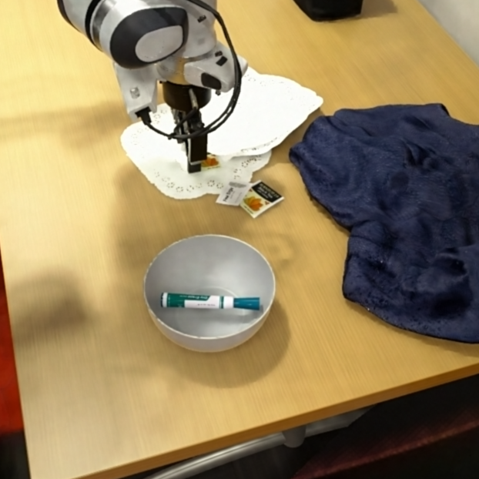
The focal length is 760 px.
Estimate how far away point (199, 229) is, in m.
1.14
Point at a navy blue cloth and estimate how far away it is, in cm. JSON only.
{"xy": [439, 197], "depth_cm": 115.5}
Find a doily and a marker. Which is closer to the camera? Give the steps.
Doily: pixel (259, 130), depth ≈ 129.5 cm
Marker: pixel (189, 299), depth ≈ 100.2 cm
Comparison: 100.2 < 129.5
Answer: marker
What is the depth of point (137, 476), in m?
1.62
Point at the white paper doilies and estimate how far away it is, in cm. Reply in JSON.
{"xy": [153, 153], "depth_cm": 125.2}
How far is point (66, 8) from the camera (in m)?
1.02
